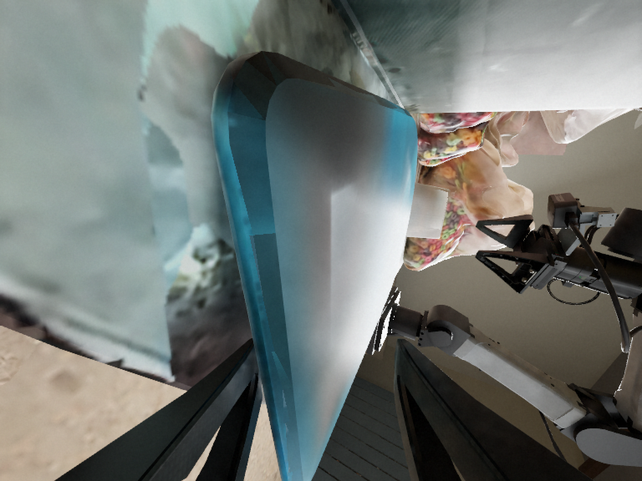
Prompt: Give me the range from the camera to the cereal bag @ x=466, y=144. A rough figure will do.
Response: roughly 41 cm

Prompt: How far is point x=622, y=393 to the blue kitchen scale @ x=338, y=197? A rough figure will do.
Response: roughly 64 cm

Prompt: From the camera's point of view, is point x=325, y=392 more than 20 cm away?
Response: no

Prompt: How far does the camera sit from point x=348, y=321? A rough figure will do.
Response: roughly 10 cm

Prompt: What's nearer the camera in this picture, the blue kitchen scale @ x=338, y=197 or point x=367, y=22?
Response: the blue kitchen scale @ x=338, y=197

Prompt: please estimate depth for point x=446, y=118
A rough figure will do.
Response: roughly 38 cm

